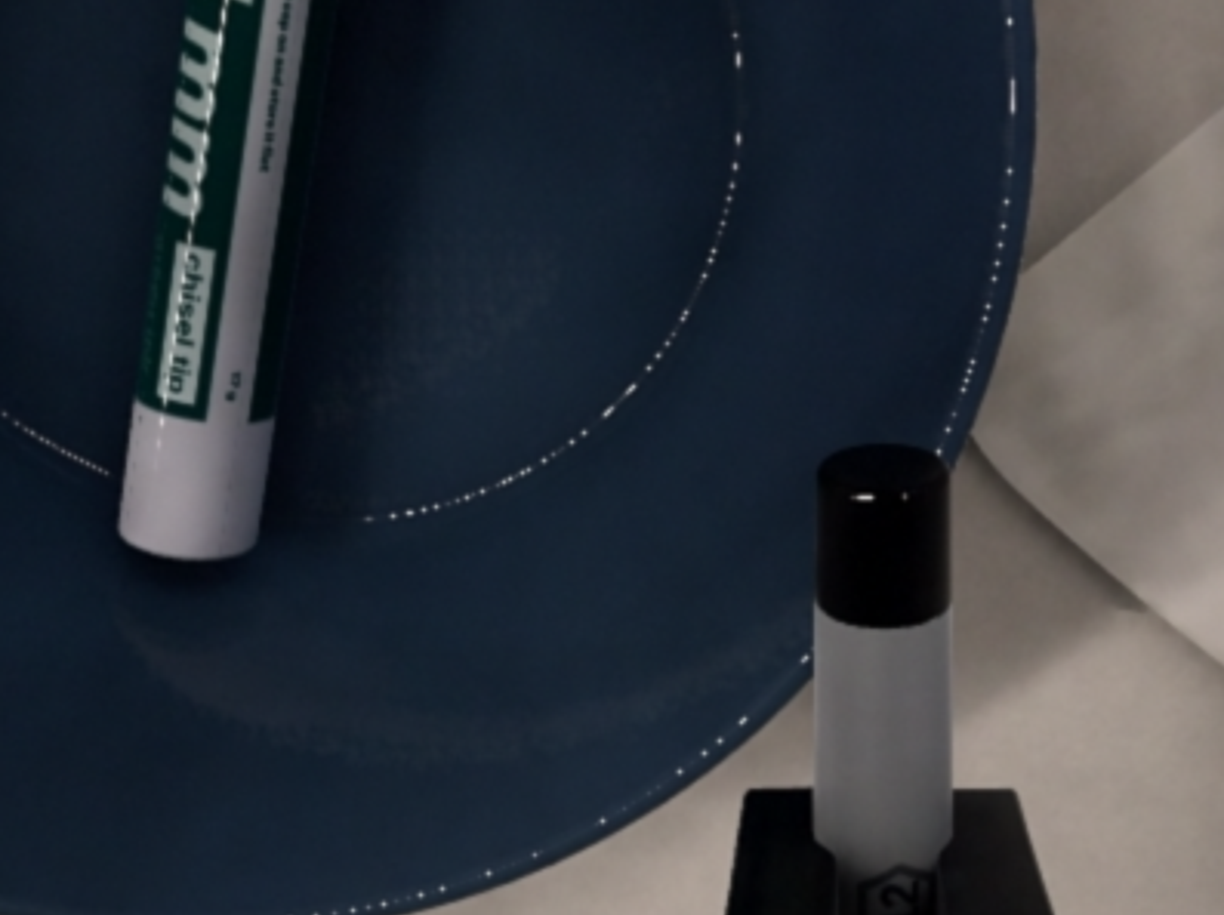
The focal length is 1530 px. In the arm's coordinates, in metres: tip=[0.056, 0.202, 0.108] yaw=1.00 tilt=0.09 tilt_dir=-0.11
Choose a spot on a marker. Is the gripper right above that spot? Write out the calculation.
Marker: pixel (180, 485)
Going straight down, the gripper lands at: (829, 495)
Error right in the picture ≈ -0.085 m
Error up in the picture ≈ 0.011 m
Picture right, in the arm's axes = (cos(yaw), sin(yaw)) = (cos(1.00), sin(1.00)) = (0.540, 0.841)
Picture up, in the arm's axes = (-sin(yaw), cos(yaw)) = (-0.841, 0.540)
Move = error right × picture right + error up × picture up = -0.085 × (0.540, 0.841) + 0.011 × (-0.841, 0.540) = (-0.055, -0.066) m
New position = tip + move = (0.056, 0.202) + (-0.055, -0.066) = (0.001, 0.136) m
Length of the move = √((-0.055)² + (-0.066)²) = 0.086 m
Lined up (within 0.02 m)? 0.086 ≥ 0.02, so no
